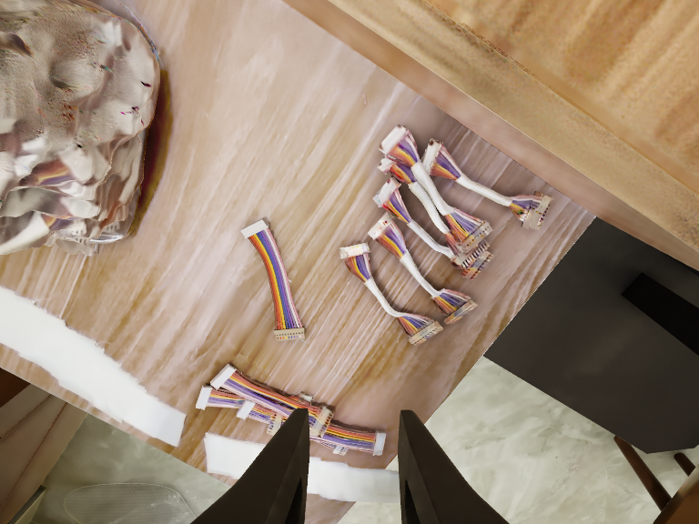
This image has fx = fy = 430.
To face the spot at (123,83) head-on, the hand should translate 6 in to the left and 3 in up.
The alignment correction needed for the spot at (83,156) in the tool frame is 6 in to the left and 1 in up.
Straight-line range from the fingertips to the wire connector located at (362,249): 9 in.
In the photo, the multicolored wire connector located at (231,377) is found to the left of the gripper.
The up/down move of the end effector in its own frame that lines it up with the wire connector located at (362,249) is 2 in down.
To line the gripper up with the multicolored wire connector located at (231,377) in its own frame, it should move 4 in to the left and 7 in down.
